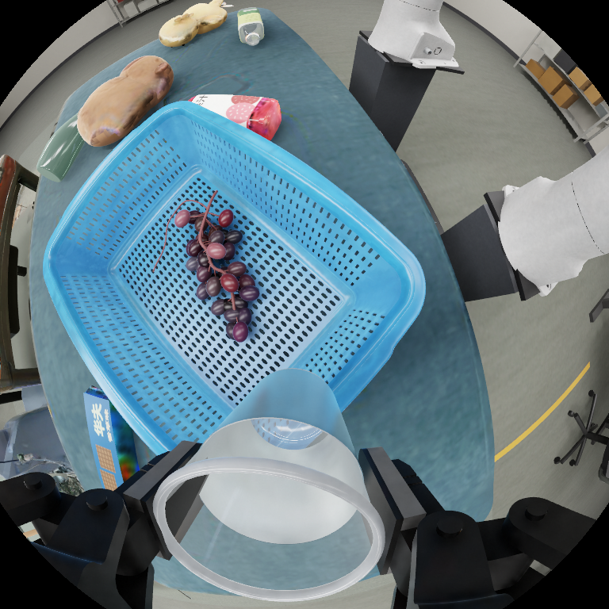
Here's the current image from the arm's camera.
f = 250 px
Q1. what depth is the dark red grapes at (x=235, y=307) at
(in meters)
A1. 0.255 m

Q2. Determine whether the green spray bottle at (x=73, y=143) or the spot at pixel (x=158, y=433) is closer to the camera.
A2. the spot at pixel (x=158, y=433)

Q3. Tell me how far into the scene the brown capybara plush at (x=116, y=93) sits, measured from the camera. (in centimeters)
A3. 22.2 cm

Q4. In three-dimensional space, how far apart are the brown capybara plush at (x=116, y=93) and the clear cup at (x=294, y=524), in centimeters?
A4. 54.9 cm

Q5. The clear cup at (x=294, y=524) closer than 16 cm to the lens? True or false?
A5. true

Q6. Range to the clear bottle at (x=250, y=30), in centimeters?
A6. 27.9 cm

